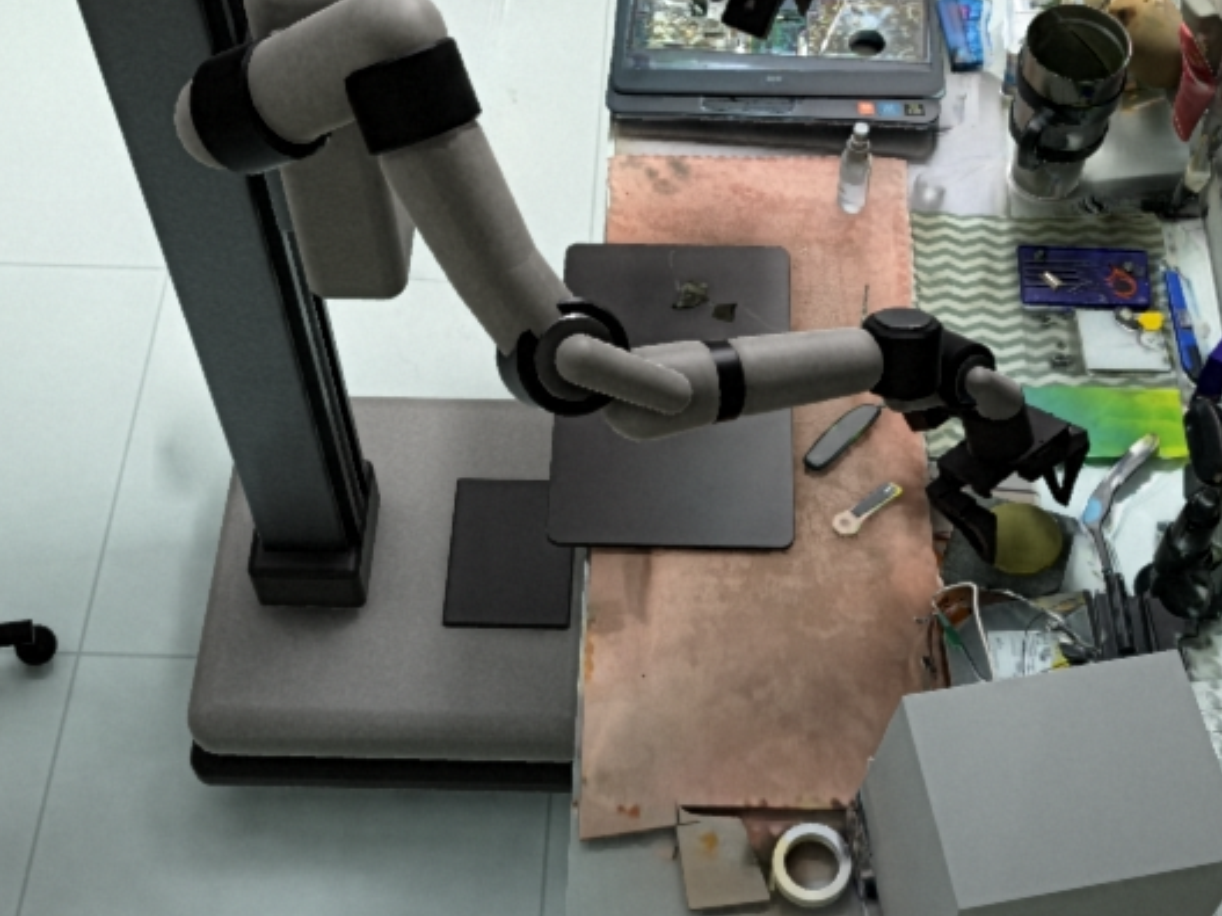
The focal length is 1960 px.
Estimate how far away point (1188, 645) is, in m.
1.614
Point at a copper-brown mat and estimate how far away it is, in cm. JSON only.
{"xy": [840, 645], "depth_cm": 166.7}
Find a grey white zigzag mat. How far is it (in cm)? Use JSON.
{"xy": [970, 286], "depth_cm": 189.8}
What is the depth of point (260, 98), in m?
1.434
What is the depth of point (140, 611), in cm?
250.2
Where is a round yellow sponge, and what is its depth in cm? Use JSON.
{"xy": [1023, 541], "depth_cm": 171.5}
